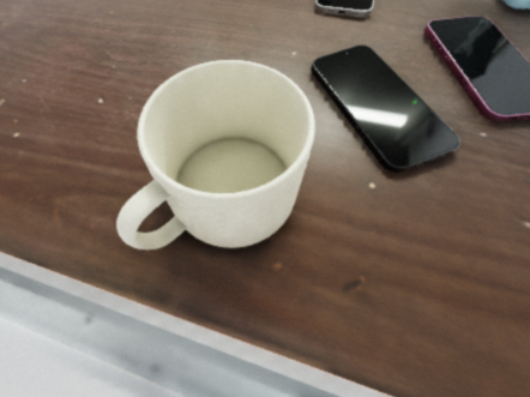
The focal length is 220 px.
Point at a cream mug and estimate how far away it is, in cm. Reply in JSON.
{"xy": [200, 139], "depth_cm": 19.5}
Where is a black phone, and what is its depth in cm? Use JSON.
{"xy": [416, 127], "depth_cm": 20.0}
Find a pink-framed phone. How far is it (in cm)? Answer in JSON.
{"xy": [500, 66], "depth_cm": 22.9}
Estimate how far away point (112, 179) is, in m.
0.20
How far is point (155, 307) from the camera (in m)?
0.15
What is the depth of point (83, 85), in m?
0.25
